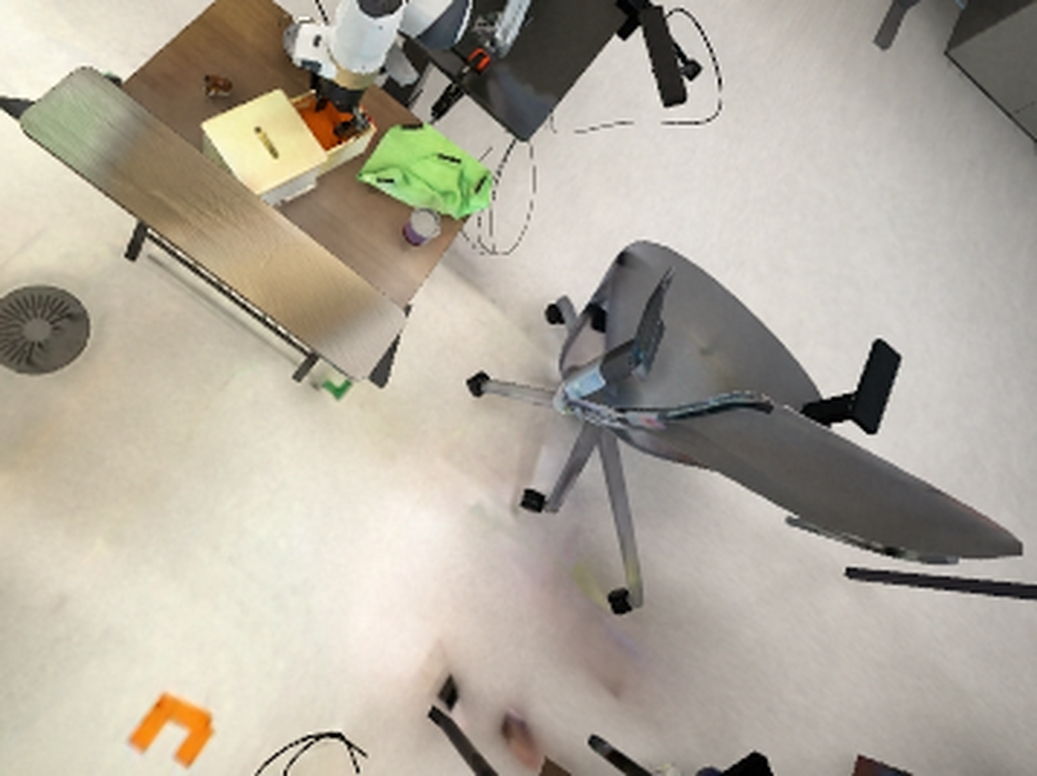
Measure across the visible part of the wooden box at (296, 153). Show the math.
Actual size ≈ 18.1 cm
Opposite edges: (266, 92), (314, 187)
Size in pixels = √((314 - 266)² + (187 - 92)²) = 106 px
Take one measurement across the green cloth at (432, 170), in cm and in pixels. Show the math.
Actual size ≈ 23.8 cm
Opposite edges: (379, 145), (489, 197)
Size in pixels = √((489 - 379)² + (197 - 145)²) = 122 px
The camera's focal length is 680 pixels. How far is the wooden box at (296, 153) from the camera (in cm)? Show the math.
Depth = focal length · actual size / size in pixels = 680 · 18.1 / 106 = 116.1 cm
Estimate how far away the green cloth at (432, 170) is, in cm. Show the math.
Depth = focal length · actual size / size in pixels = 680 · 23.8 / 122 = 132.7 cm
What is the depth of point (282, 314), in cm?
103.9
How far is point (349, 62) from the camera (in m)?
0.988
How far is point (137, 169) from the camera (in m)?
1.018
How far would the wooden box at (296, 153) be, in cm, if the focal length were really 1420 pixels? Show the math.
Depth = focal length · actual size / size in pixels = 1420 · 18.1 / 106 = 242.5 cm
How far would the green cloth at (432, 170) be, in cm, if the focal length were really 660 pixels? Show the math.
Depth = focal length · actual size / size in pixels = 660 · 23.8 / 122 = 128.8 cm
